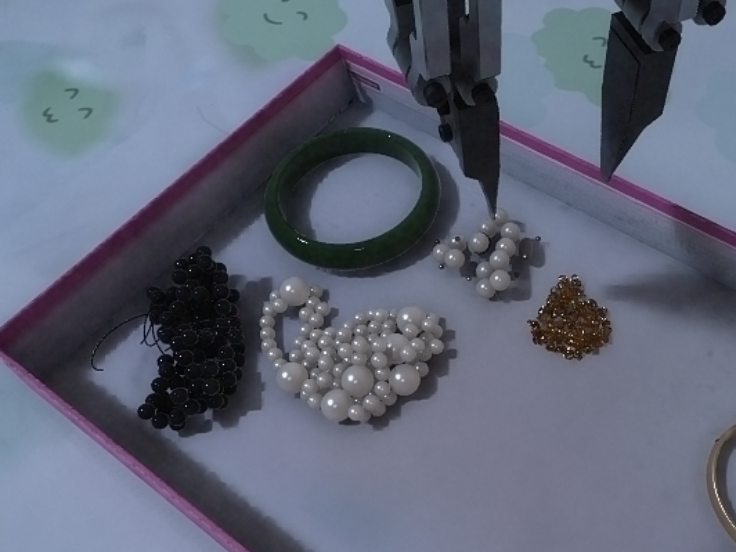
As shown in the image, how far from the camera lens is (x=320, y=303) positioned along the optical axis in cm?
29.5

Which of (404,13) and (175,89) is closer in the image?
(404,13)

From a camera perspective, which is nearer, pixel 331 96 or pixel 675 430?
pixel 675 430

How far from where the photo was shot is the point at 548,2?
1.275ft

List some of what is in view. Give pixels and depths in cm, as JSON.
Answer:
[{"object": "golden-brown beaded jewelry", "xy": [551, 347], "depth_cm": 26.7}, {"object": "green jade bangle", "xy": [414, 228], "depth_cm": 29.9}, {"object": "black bead necklace", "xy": [191, 320], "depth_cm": 29.2}, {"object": "white pearl necklace", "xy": [339, 389], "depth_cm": 26.8}]

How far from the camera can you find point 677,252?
27.8 cm

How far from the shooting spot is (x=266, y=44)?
40.3 centimetres

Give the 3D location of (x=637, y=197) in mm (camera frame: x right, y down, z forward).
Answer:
(107, -32, 273)

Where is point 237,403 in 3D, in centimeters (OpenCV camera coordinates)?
(-4.8, 4.9, 28.3)

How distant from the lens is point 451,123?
0.668ft

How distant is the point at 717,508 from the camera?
0.22 m

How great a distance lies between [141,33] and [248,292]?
190mm

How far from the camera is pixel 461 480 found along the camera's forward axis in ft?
0.81

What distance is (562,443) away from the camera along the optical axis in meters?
0.25

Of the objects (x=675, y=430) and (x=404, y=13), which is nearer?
(x=404, y=13)

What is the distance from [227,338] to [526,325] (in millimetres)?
116

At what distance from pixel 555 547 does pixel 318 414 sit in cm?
10.0

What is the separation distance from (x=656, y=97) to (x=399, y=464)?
151mm
